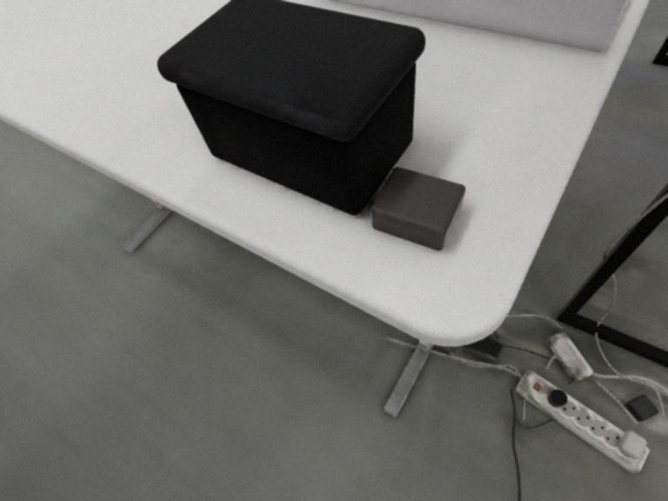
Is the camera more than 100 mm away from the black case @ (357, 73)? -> yes
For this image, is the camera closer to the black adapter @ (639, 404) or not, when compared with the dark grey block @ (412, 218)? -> no
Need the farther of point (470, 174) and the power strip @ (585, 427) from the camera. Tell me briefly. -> The power strip @ (585, 427) is the farther one.
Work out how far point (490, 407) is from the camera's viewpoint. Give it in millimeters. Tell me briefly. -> Looks like 930 mm.
